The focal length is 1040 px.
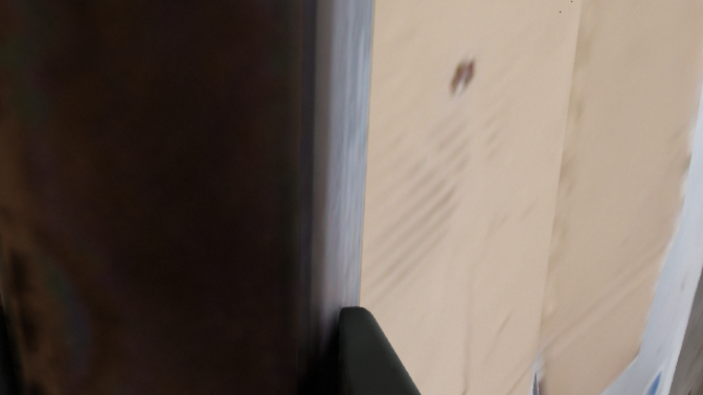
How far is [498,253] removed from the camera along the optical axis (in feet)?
0.83

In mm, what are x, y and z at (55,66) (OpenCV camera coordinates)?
(-24, -11, 83)

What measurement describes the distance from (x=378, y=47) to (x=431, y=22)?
0.054ft

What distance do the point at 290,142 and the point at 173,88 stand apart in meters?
0.01

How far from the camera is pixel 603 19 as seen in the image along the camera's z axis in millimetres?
254

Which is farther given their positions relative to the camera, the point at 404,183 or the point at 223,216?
the point at 404,183

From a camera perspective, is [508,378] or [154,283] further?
[508,378]

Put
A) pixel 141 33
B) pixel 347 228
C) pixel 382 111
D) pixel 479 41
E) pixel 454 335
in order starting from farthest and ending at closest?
pixel 454 335 → pixel 479 41 → pixel 382 111 → pixel 347 228 → pixel 141 33

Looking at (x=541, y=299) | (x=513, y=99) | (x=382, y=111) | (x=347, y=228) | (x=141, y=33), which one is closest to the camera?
(x=141, y=33)

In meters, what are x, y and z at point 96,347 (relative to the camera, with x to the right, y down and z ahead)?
(-0.024, 0.014, 0.098)

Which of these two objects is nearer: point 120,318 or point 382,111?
point 120,318

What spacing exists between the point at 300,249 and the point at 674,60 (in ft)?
0.77

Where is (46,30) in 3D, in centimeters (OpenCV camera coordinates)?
(-2.4, -1.3, 8.2)

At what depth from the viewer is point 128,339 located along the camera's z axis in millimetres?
96

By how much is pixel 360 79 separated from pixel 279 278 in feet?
0.07

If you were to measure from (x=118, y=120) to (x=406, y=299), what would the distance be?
0.455 ft

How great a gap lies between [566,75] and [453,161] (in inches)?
1.99

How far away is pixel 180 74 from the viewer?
0.265 feet

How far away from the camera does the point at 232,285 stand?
0.296 ft

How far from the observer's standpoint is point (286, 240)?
3.42 inches

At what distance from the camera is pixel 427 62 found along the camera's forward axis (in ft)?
0.61

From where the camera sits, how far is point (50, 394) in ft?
0.34

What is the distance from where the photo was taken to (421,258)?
0.22 metres
